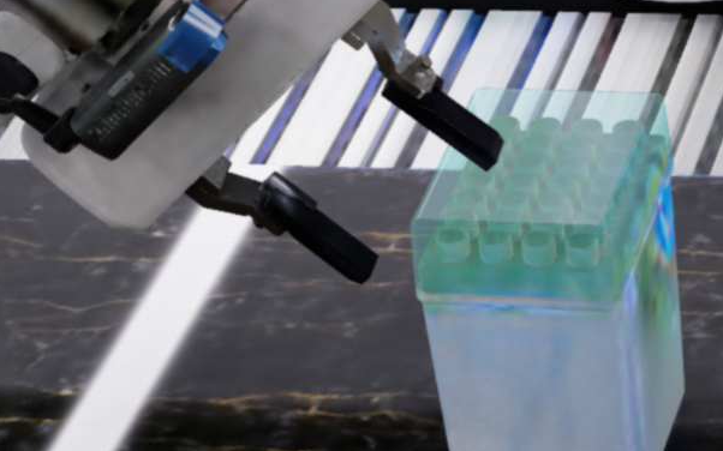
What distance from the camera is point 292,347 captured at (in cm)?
176.7

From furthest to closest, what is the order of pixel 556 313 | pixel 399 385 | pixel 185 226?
pixel 185 226
pixel 399 385
pixel 556 313

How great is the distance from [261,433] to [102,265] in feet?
0.625

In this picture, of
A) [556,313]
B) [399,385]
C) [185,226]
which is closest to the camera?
[556,313]

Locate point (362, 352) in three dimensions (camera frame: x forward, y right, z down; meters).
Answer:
(1.756, 0.000, 0.061)

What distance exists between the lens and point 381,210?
6.135 feet

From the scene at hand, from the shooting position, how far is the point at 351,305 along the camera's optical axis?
1.794 meters

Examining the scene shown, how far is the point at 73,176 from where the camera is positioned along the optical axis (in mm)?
1579

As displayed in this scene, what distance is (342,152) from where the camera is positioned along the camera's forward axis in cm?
195.0

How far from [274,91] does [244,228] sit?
346mm

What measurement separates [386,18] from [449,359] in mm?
155

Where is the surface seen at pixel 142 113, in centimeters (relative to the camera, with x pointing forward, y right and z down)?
(150.1, -9.0, -4.6)

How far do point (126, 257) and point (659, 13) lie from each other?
35.3 cm

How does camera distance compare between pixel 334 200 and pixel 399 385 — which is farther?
pixel 334 200

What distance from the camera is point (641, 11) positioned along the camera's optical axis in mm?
2023

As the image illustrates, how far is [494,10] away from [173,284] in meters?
0.314

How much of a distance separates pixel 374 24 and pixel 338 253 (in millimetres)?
125

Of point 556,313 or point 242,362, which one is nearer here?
point 556,313

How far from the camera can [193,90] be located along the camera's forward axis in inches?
60.66

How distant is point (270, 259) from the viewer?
1.841 metres

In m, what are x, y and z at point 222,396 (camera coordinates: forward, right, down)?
(1.737, -0.066, 0.082)

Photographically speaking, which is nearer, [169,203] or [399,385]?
[169,203]

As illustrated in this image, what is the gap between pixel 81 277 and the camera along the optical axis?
72.83 inches
